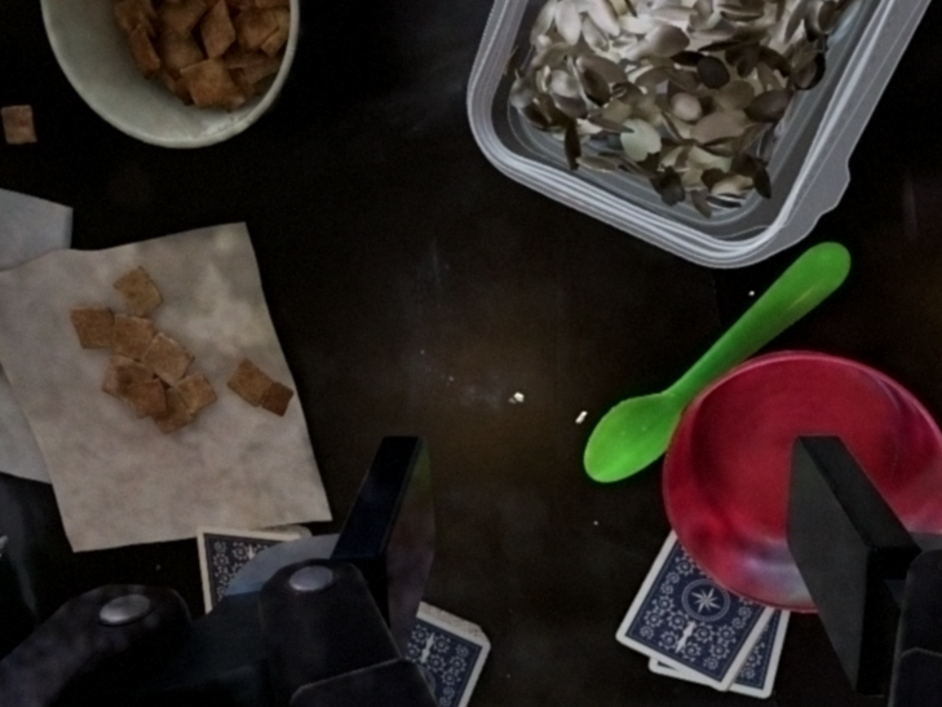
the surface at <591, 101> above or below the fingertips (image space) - Above.
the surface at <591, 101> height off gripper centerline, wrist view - Up 5.3 cm.
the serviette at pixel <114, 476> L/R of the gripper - Left.
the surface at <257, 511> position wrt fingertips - Left 16.9 cm, down 16.8 cm, forward 29.2 cm.
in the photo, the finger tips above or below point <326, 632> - Above.
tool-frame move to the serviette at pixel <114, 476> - Left 25.3 cm, down 15.6 cm, forward 30.8 cm.
